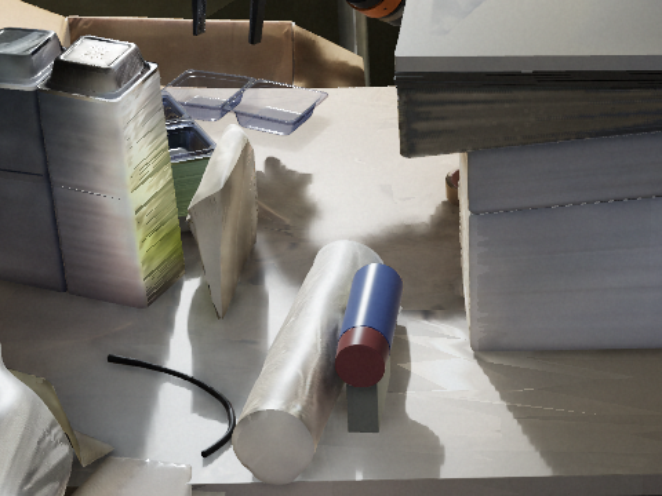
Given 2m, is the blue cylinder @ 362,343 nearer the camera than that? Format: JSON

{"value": false}

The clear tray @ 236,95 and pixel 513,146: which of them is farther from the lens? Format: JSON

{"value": "clear tray @ 236,95"}

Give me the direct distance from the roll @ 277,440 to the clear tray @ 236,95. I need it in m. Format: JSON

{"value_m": 0.90}

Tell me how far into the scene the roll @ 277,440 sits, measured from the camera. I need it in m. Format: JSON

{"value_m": 2.90}

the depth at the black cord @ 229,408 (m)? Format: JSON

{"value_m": 3.04}

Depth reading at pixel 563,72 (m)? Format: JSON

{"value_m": 2.96}

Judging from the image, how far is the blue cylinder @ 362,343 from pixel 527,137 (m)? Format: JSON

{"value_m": 0.29}

